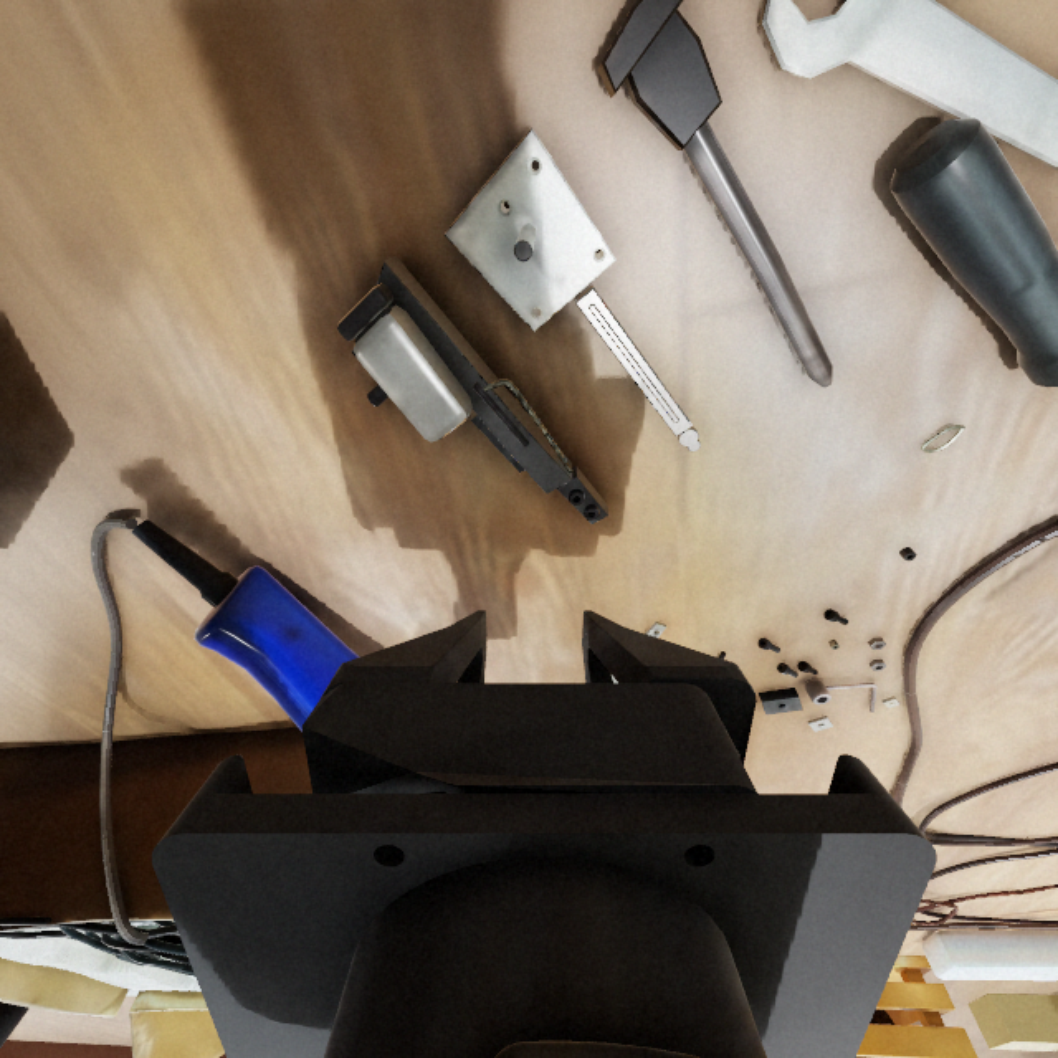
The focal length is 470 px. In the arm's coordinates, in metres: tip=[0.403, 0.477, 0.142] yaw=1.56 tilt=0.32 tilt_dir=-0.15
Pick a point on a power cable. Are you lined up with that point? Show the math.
Power cable: at (98, 564)
Going straight down, the gripper lands at: (538, 548)
Offset right in the image: about -0.196 m
Offset up in the image: about -0.012 m
Image right, in the arm's axes = (cos(yaw), sin(yaw)) = (cos(1.56), sin(1.56)) = (0.011, 1.000)
Image up, in the arm's axes = (-sin(yaw), cos(yaw)) = (-1.000, 0.011)
Move = offset right * image right + offset up * image up = -0.196 * (0.011, 1.000) + (-0.012) * (-1.000, 0.011) = (0.010, -0.196) m
New position = tip + move = (0.403, 0.477) + (0.010, -0.196) = (0.413, 0.281) m
Length of the move = sqrt(0.010^2 + (-0.196)^2) = 0.196 m
Lined up (within 0.02 m)? 0.196 >= 0.02, so no
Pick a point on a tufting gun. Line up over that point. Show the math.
Tufting gun: at (273, 655)
Going straight down, the gripper lands at: (538, 548)
Offset right in the image: about -0.108 m
Offset up in the image: about -0.032 m
Image right, in the arm's axes = (cos(yaw), sin(yaw)) = (cos(1.56), sin(1.56)) = (0.011, 1.000)
Image up, in the arm's axes = (-sin(yaw), cos(yaw)) = (-1.000, 0.011)
Move = offset right * image right + offset up * image up = -0.108 * (0.011, 1.000) + (-0.032) * (-1.000, 0.011) = (0.031, -0.108) m
New position = tip + move = (0.403, 0.477) + (0.031, -0.108) = (0.434, 0.369) m
Length of the move = sqrt(0.031^2 + (-0.108)^2) = 0.112 m
Lined up before the move (within 0.02 m)? 0.112 >= 0.02, so no
